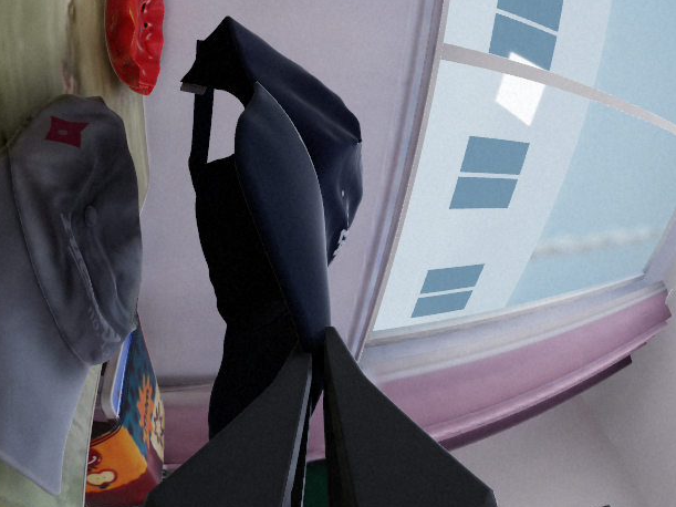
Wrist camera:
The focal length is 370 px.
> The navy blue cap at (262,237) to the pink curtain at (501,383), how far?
It comes to 1.282 m.
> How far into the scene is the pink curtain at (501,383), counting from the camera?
Roughly 1.131 m.
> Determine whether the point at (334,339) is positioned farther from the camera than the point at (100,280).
nope
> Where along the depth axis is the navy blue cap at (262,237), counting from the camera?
About 0.087 m.
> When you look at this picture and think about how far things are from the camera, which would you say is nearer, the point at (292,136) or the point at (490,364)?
The point at (292,136), I think.
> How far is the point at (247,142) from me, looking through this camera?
That's 0.102 m.
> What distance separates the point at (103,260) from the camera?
0.246 m or so.
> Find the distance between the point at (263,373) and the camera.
It's 0.167 m away.
